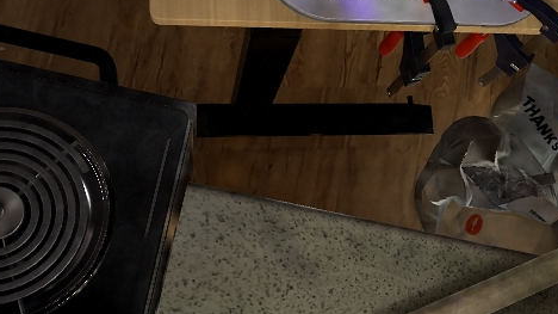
Please report the distance between the lens and point [343, 92]. I need it in metres. Number only. -> 1.69
How far away does point [409, 109] sit from the point where this was shot, in metres? Number only. -> 1.60
How far is point [401, 84] from me, looking through this camera, in metres? Number only. -> 0.96
Any idea how far point [401, 84] is from point [456, 147], in metres? Number only. -> 0.45
